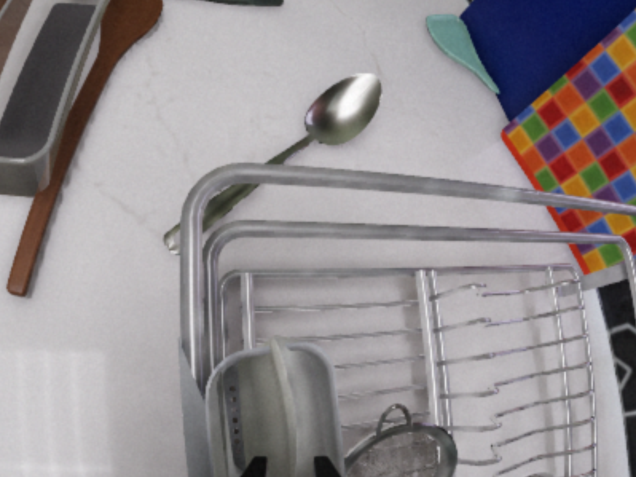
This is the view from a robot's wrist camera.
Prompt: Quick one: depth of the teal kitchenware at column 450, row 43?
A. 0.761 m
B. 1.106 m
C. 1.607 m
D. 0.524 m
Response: D

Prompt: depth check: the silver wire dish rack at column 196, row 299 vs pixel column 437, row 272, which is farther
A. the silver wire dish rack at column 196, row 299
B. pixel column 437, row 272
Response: B

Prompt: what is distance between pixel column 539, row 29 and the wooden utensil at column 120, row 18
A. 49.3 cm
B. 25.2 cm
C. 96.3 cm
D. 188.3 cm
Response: A

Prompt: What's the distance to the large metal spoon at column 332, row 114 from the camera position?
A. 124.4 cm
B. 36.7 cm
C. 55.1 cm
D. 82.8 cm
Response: B

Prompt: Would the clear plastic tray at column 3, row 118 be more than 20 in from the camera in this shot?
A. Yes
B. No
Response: B

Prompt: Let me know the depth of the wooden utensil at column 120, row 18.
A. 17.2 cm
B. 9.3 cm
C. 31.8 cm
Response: C

